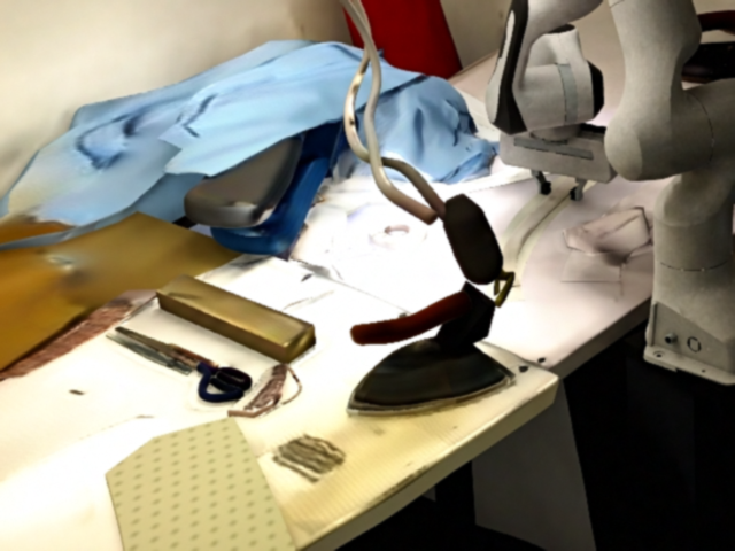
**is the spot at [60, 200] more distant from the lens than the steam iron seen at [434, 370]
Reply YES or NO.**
YES

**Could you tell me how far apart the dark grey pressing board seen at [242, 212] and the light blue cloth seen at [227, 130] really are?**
0.26m

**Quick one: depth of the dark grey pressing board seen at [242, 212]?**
3.78m

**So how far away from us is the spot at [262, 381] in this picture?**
3.52m

